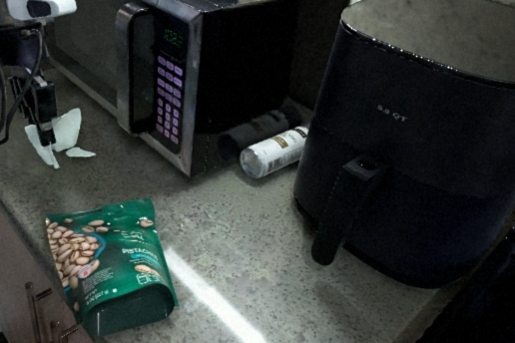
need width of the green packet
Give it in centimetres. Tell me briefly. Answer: About 12.9 centimetres across.
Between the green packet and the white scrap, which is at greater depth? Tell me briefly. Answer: The white scrap is farther.
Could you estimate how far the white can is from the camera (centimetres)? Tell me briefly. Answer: Somewhere near 75.5 centimetres.
